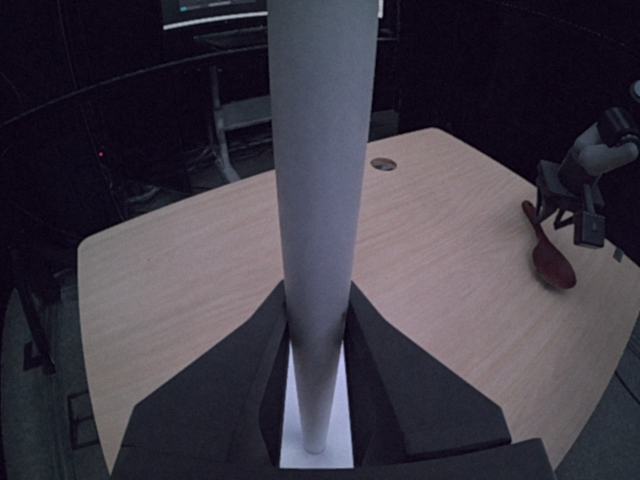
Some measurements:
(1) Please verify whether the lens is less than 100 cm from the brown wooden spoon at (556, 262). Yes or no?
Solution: yes
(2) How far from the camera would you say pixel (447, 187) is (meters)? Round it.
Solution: About 0.55 m from the camera.
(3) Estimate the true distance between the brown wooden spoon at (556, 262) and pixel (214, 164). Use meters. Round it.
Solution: Estimated: 1.77 m.
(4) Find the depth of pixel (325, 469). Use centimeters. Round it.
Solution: The camera is 4 cm from pixel (325, 469).
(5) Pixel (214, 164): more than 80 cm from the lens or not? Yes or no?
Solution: yes
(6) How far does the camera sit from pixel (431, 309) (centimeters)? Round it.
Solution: Pixel (431, 309) sits about 36 cm away.
